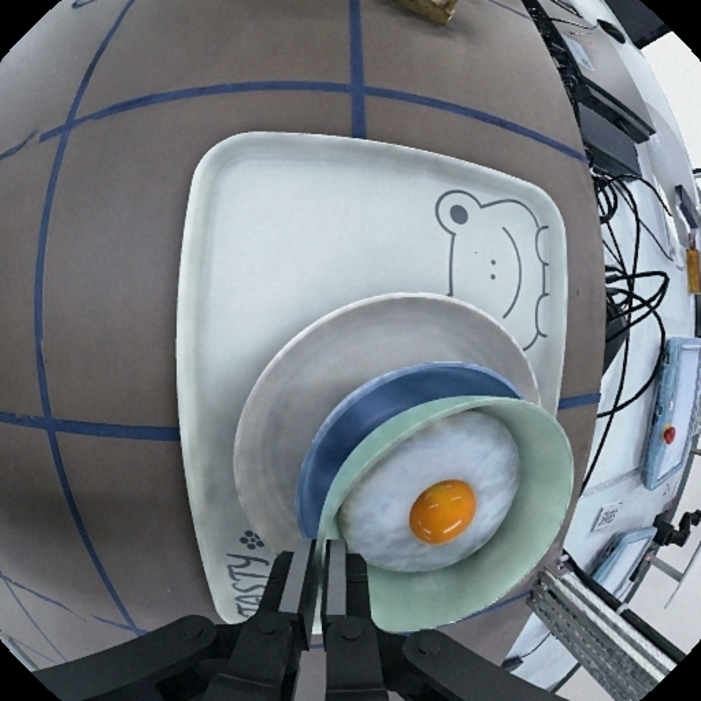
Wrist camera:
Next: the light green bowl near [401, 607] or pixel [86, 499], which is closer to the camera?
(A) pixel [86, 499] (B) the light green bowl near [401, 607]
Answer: (B) the light green bowl near [401, 607]
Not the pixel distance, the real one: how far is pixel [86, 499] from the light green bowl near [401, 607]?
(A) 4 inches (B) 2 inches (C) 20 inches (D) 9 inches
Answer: (D) 9 inches
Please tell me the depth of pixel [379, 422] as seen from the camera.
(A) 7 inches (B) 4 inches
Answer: (A) 7 inches
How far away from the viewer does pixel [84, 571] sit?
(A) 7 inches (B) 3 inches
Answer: (A) 7 inches
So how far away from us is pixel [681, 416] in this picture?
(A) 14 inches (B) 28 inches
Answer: (A) 14 inches
